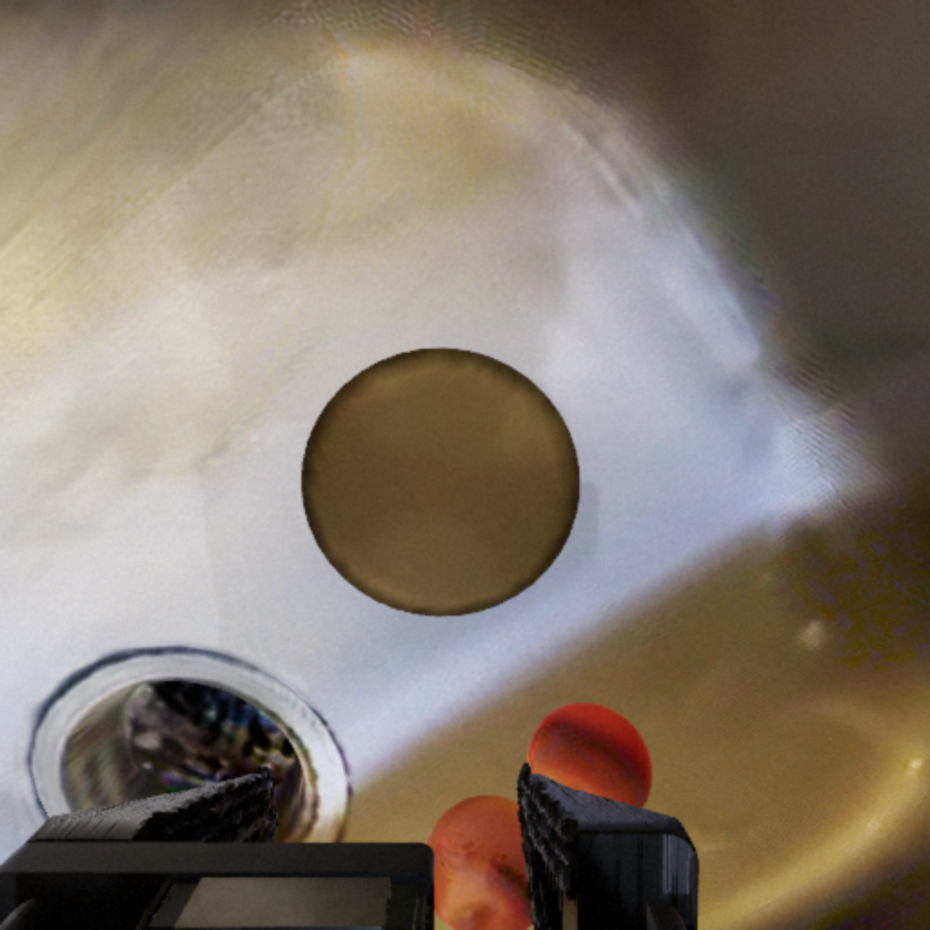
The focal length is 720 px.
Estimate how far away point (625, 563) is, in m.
0.226
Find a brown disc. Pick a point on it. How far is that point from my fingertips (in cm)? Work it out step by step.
Where the fingertips would meet: at (398, 795), depth ≈ 19.6 cm
Brown disc: at (467, 464), depth ≈ 20.1 cm
Forward = object depth − fingertip depth = 20.1 − 19.6 = 0.5 cm
Right of the fingertips ≈ 1.9 cm
Down from the fingertips ≈ -9.1 cm
Straight-line distance = √(forward² + right² + down²) = √(0.5² + 1.9² + (-9.1)²) = 9.3 cm
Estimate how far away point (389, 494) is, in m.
0.204
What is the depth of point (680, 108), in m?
0.156
